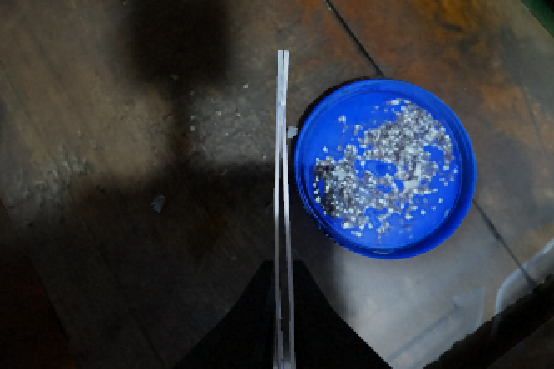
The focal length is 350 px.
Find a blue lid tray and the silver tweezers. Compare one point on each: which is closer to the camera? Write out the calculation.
Blue lid tray: pixel (368, 97), depth ≈ 17.7 cm
Silver tweezers: pixel (280, 105), depth ≈ 11.4 cm
Compare the depths: 11.4 < 17.7
Closer: silver tweezers
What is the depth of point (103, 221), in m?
0.17
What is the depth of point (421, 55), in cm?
18.3
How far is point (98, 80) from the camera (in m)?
0.18
